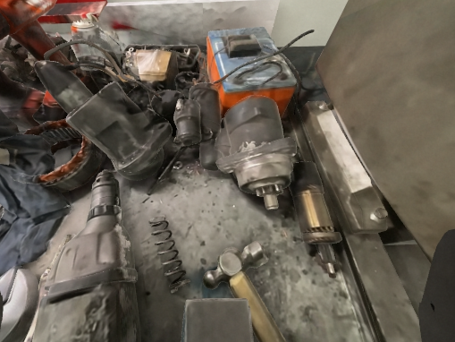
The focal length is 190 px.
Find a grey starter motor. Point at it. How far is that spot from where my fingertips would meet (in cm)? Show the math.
Where the fingertips would meet: pixel (209, 281), depth ≈ 6.4 cm
Grey starter motor: pixel (257, 166), depth ≈ 25.7 cm
Forward = object depth - fingertip depth = 25.7 - 6.4 = 19.3 cm
Right of the fingertips ≈ 7.3 cm
Down from the fingertips ≈ -2.9 cm
Distance = √(forward² + right² + down²) = √(19.3² + 7.3² + (-2.9)²) = 20.8 cm
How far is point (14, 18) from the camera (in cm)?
25.4
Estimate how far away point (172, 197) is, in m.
0.32
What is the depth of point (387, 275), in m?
0.24
